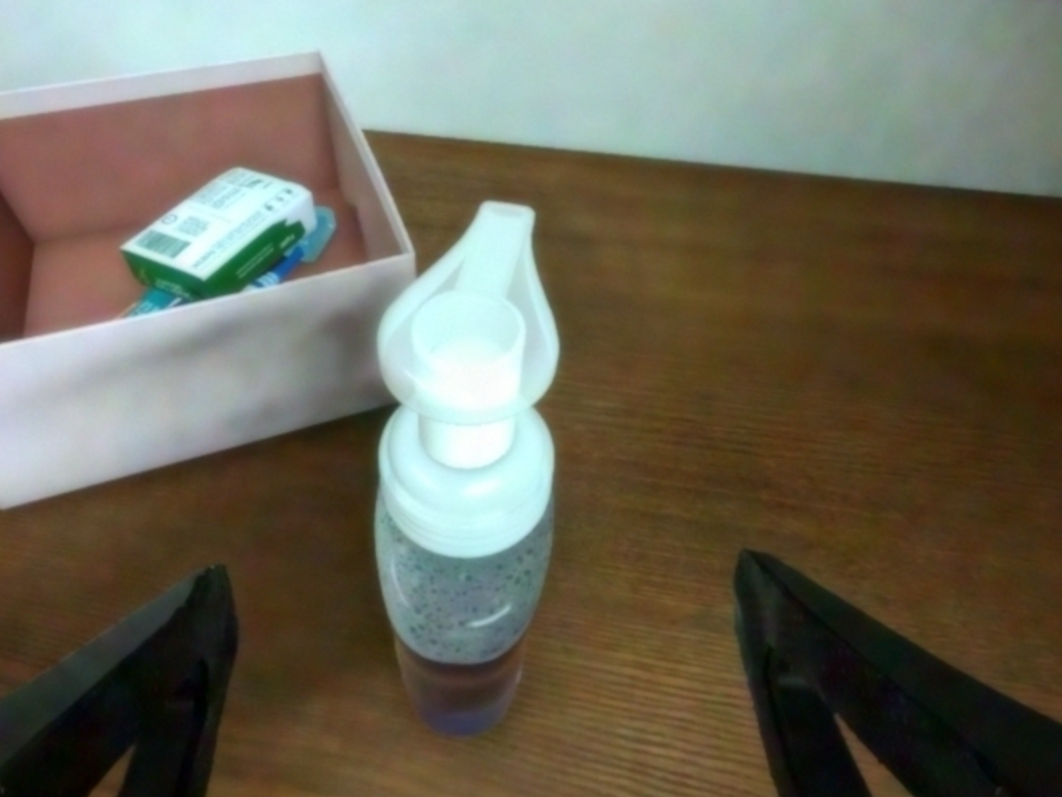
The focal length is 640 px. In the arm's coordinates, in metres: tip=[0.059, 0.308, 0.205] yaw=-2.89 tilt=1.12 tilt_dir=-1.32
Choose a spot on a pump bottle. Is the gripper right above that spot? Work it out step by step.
Pump bottle: at (491, 604)
Going straight down, the gripper lands at: (470, 772)
Gap right in the picture ≈ 0.004 m
Gap up in the picture ≈ 0.020 m
Picture right, in the arm's axes = (cos(yaw), sin(yaw)) = (cos(-2.89), sin(-2.89)) = (-0.969, -0.249)
Picture up, in the arm's axes = (-sin(yaw), cos(yaw)) = (0.249, -0.969)
Move = gap right * picture right + gap up * picture up = 0.004 * (-0.969, -0.249) + 0.020 * (0.249, -0.969) = (0.001, -0.020) m
Target = tip + move = (0.059, 0.308) + (0.001, -0.020) = (0.060, 0.288) m
Distance to move = sqrt(0.001^2 + (-0.020)^2) = 0.02002 m
Lined up (within 0.02 m)? 0.02002 >= 0.02, so no
